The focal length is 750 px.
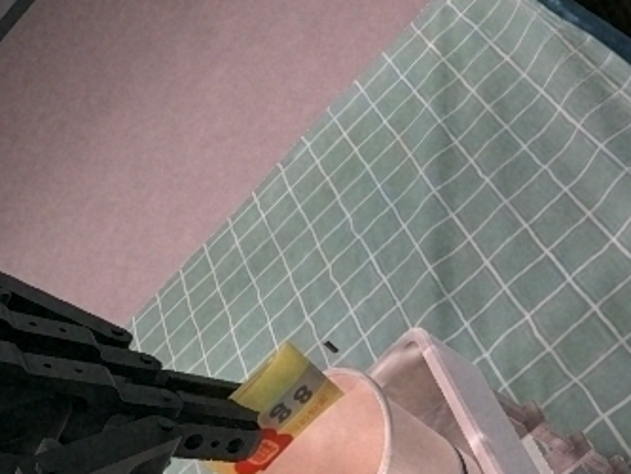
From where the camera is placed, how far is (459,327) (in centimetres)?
65.4

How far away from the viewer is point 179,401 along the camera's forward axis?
0.259 m

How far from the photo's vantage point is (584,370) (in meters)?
0.544

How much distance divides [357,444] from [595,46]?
501 millimetres

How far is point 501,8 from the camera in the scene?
0.828 meters

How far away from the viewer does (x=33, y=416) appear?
22.2 cm

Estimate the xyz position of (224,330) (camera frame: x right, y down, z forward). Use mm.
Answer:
(-101, 112, 906)

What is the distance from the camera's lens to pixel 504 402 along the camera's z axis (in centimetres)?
40.1

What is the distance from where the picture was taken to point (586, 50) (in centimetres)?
70.1

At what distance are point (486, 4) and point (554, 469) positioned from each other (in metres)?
0.575

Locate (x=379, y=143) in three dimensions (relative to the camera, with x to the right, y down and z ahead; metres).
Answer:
(0.077, -0.105, 0.872)

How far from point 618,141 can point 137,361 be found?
48.6 cm

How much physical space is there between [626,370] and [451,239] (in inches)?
9.29

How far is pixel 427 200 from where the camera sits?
0.758 meters

